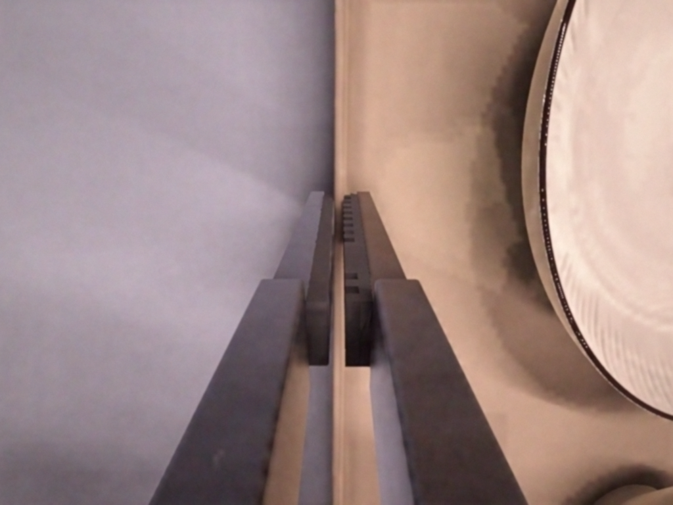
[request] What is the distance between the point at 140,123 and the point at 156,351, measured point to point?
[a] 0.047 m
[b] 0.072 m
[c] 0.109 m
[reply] b
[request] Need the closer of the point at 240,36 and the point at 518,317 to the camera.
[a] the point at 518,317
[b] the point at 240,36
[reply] b
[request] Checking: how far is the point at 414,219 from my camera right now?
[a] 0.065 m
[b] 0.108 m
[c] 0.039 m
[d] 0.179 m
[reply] b
